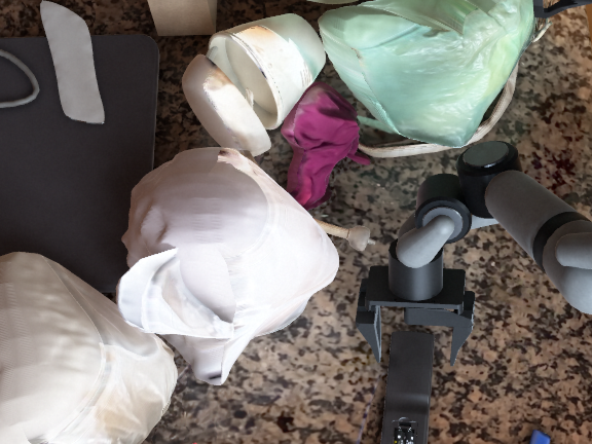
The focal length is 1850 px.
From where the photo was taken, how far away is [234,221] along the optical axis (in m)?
1.897

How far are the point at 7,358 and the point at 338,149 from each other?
1.501 ft

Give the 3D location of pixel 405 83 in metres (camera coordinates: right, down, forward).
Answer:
(0.119, -0.150, 2.014)

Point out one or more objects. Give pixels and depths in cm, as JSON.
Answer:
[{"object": "white plastic bag", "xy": [195, 246], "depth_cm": 191.1}, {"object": "magenta cloth", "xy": [322, 131], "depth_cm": 210.0}, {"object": "thin beige rod", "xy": [355, 237], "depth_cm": 205.4}, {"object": "light grey flat strip", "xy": [67, 61], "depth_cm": 219.9}]

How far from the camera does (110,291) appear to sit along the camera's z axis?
2.088m

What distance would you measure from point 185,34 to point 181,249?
395 mm

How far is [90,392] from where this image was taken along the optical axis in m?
1.878

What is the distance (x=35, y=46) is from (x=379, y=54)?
18.43 inches

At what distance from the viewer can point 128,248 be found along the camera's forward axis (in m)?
2.003

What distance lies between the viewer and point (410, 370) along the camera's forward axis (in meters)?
2.005

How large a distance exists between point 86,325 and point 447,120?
475 mm

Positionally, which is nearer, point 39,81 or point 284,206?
point 284,206

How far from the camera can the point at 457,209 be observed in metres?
1.864

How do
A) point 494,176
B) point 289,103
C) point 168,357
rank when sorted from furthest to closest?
point 289,103 > point 168,357 > point 494,176

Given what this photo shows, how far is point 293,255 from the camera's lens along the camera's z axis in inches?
75.06

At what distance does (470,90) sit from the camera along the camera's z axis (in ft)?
6.732

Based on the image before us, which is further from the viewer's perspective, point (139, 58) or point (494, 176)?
point (139, 58)

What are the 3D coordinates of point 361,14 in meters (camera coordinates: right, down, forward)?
(0.069, -0.220, 1.967)
